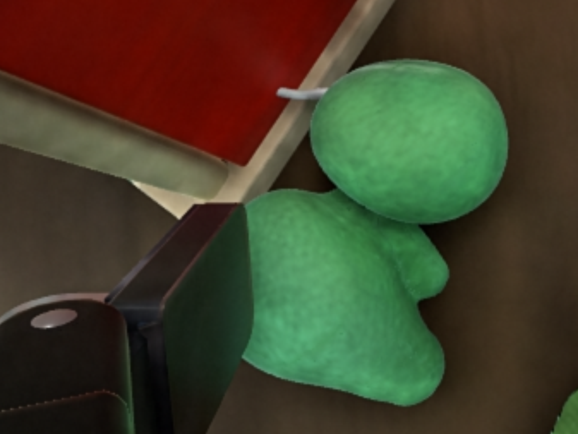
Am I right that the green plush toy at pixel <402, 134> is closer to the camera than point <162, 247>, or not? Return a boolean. false
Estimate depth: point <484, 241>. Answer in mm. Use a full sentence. Seen from the camera, point <484, 241> lies at a depth of 157 mm.
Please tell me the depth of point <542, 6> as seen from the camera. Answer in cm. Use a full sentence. Point <542, 6> is at a depth of 15.8 cm.
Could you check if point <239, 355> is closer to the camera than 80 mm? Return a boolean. false
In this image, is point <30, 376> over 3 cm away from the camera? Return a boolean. true
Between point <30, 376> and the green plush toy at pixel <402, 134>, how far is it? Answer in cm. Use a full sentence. Measured in 3D, the distance from the green plush toy at pixel <402, 134> to point <30, 376> is 8.1 cm.
